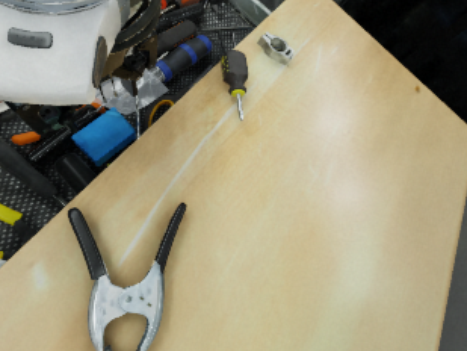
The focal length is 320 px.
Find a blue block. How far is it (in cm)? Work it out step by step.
Location: (88, 139)
Endpoints: (93, 121), (116, 152)
Size in pixels = √((116 - 93)² + (152 - 121)²) = 39 px
Real size ≈ 5.0 cm
Depth = focal length · real size / size in pixels = 320 · 5.0 / 39 = 41.0 cm
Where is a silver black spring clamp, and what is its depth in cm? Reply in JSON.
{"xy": [139, 294], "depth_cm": 27.6}
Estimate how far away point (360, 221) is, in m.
0.442
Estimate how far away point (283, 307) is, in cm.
35.2
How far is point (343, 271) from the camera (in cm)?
40.1
